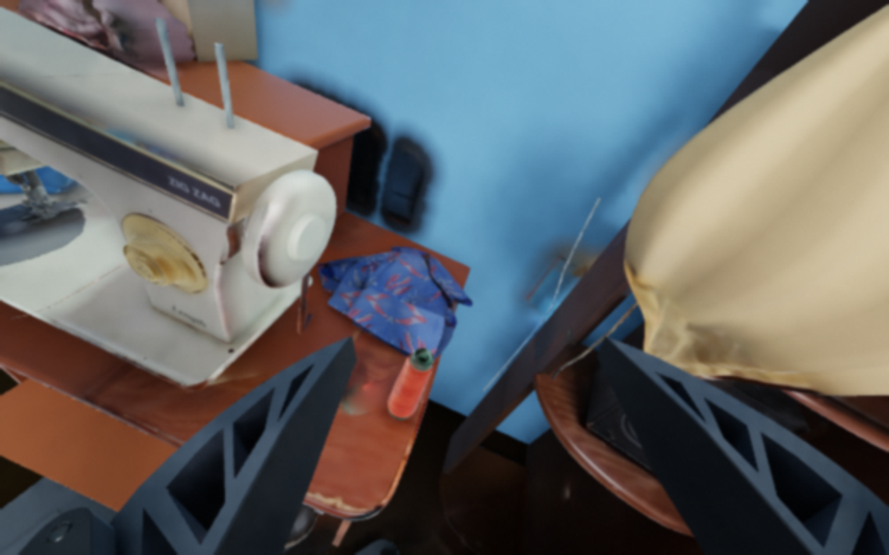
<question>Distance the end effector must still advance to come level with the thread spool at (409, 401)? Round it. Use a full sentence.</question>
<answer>Along the tool axis, the thread spool at (409, 401) sits beyond the tool tip by 14 centimeters.</answer>
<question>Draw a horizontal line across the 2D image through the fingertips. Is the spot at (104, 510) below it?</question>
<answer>Yes.</answer>
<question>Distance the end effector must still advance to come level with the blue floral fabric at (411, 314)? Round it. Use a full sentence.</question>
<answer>Along the tool axis, the blue floral fabric at (411, 314) sits beyond the tool tip by 30 centimeters.</answer>
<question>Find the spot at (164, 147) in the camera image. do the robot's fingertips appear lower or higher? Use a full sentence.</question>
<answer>In the camera image, the robot's fingertips appear lower than the spot at (164, 147).</answer>
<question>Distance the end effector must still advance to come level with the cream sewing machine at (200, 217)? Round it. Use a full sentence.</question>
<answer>Along the tool axis, the cream sewing machine at (200, 217) sits beyond the tool tip by 13 centimeters.</answer>
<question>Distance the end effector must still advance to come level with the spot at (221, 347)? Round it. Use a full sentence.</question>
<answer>Along the tool axis, the spot at (221, 347) sits beyond the tool tip by 15 centimeters.</answer>
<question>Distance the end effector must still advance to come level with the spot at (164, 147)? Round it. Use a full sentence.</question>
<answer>Along the tool axis, the spot at (164, 147) sits beyond the tool tip by 13 centimeters.</answer>
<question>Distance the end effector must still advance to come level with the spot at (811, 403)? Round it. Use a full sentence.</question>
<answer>Along the tool axis, the spot at (811, 403) sits beyond the tool tip by 10 centimeters.</answer>
